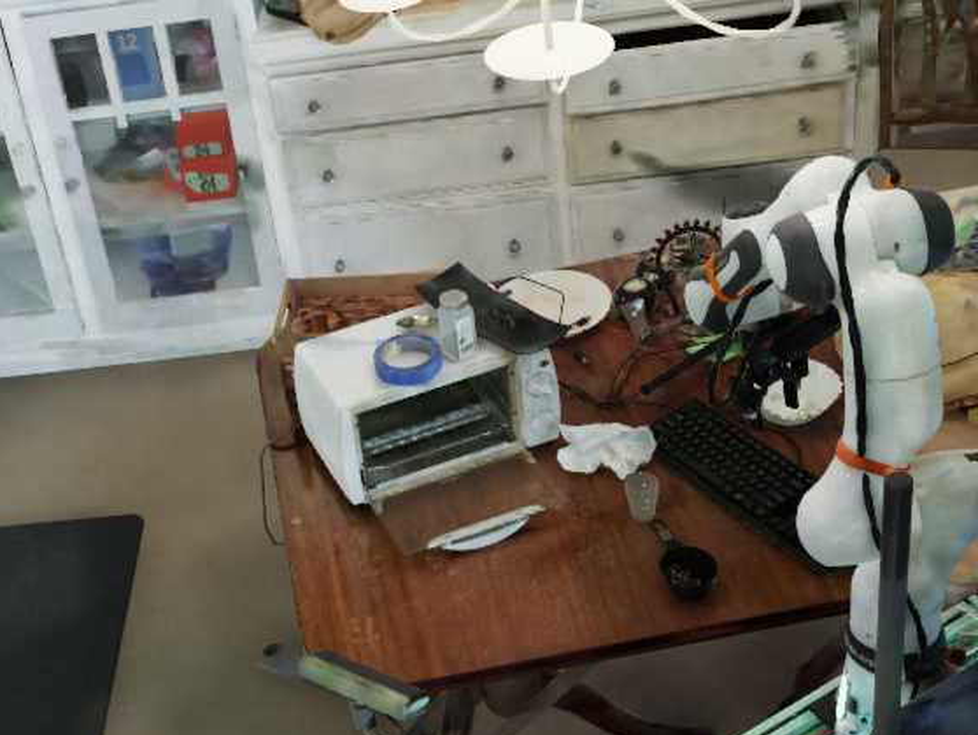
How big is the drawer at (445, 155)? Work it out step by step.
Actual span ~ 63.8 cm
Edges: (287, 175), (549, 142)
Apparent span = sqrt((549 - 287)**2 + (175 - 142)**2) = 264 px
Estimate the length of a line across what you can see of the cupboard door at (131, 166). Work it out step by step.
Actual span ~ 49.4 cm
Edges: (63, 179), (259, 144)
Apparent span = sqrt((259 - 63)**2 + (179 - 144)**2) = 199 px
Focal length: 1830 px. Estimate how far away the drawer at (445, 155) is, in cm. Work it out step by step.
Depth = focal length * actual span / apparent span = 1830 * 63.8 / 264 = 442.2 cm
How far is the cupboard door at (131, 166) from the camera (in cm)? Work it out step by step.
Depth = focal length * actual span / apparent span = 1830 * 49.4 / 199 = 454.3 cm
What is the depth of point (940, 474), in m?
2.194
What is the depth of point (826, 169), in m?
2.215
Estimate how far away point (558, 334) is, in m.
2.849
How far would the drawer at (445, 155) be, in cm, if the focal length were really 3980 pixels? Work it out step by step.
Depth = focal length * actual span / apparent span = 3980 * 63.8 / 264 = 961.8 cm
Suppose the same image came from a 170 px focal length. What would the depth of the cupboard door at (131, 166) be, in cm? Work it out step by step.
Depth = focal length * actual span / apparent span = 170 * 49.4 / 199 = 42.2 cm
